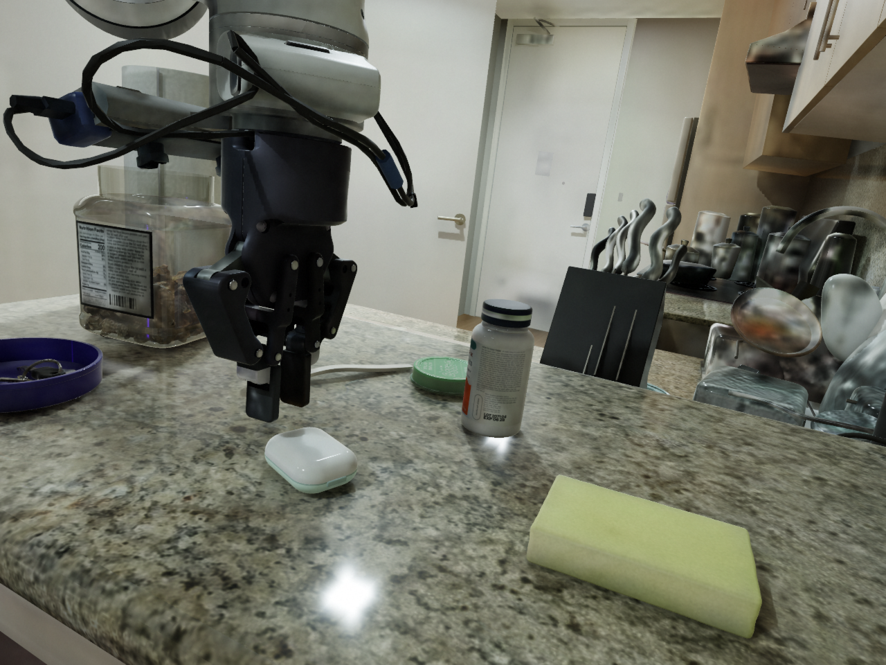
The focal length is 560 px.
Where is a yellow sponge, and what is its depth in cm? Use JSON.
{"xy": [692, 548], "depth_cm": 29.7}
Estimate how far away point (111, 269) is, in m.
0.547
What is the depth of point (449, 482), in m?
0.377
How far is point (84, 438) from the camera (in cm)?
37.8
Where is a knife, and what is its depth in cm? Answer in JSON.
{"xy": [633, 255], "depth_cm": 73.9}
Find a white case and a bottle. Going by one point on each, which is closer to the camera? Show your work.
White case: at (305, 454), depth ≈ 34.7 cm
Bottle: at (492, 404), depth ≈ 44.1 cm
Compare the depths: 34.7 < 44.1
Closer to the camera: white case
